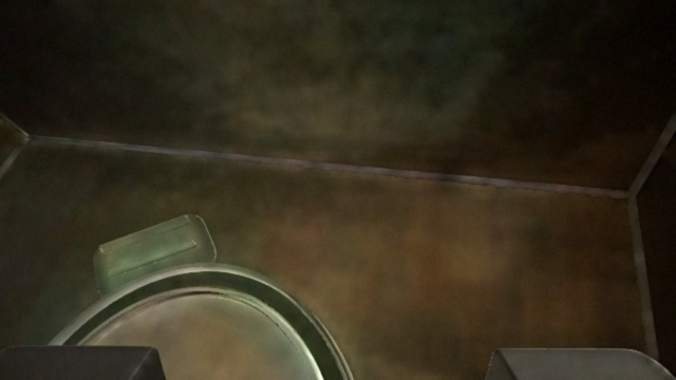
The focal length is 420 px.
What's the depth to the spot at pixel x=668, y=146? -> 16cm.
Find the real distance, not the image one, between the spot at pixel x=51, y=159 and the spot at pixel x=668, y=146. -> 35cm.
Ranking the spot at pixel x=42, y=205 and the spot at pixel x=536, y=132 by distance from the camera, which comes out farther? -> The spot at pixel x=42, y=205.
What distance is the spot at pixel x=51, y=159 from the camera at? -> 29cm.
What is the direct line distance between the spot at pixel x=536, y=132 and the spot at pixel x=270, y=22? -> 12cm.
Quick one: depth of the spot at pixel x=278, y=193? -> 23cm.
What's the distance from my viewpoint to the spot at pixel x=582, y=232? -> 19cm.
